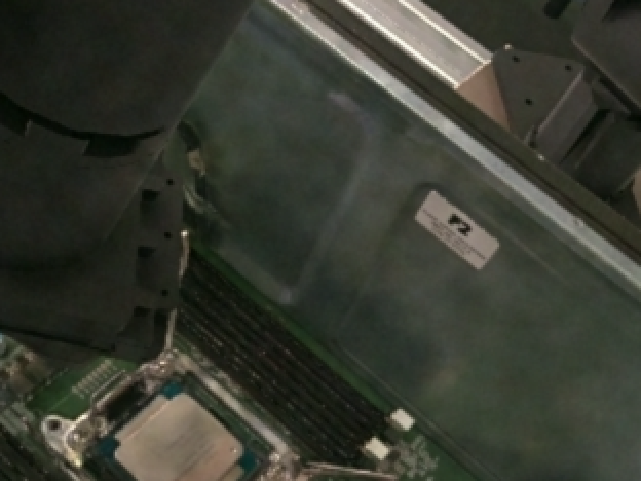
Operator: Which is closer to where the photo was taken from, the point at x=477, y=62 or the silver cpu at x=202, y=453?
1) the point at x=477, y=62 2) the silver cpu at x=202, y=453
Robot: 2
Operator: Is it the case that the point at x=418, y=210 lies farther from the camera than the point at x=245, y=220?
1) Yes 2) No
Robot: 2
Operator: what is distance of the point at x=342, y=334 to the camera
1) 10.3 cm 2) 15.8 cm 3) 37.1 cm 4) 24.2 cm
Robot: 3
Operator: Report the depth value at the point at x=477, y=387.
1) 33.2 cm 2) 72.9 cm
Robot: 1
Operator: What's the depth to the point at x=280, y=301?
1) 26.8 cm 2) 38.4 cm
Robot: 2
